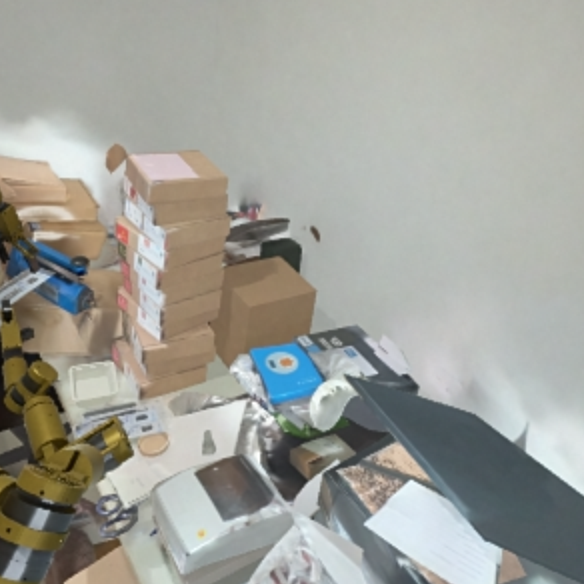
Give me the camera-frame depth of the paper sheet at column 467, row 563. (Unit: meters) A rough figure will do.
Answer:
1.2 metres
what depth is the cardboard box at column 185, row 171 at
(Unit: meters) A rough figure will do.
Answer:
1.6 metres
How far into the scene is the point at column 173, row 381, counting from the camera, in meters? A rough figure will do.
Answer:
1.9 metres
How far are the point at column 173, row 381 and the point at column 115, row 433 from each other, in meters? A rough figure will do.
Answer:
0.6 metres
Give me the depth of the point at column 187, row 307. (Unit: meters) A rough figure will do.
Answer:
1.8 metres
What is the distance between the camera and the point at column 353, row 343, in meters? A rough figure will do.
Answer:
1.8 metres
